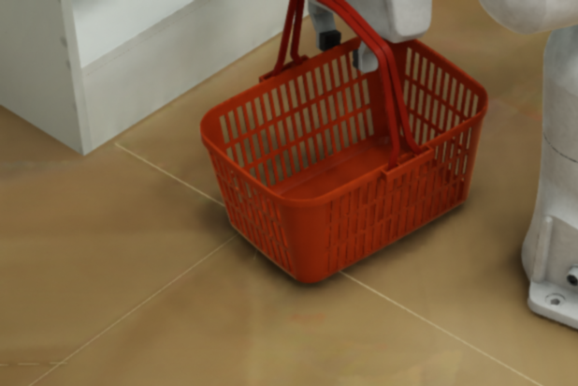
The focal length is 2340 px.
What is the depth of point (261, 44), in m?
2.273
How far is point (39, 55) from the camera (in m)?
2.114
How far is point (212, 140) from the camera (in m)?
2.018
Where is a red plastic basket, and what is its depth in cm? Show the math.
Position in the image: (296, 223)
Edge pixels: (263, 253), (420, 41)
Size in the image = √((420 − 263)² + (253 − 41)²) = 264 px
Real size ≈ 23.6 cm
Distance = focal length × real size ÷ size in the image = 2340 × 23.6 ÷ 264 = 209.2 cm
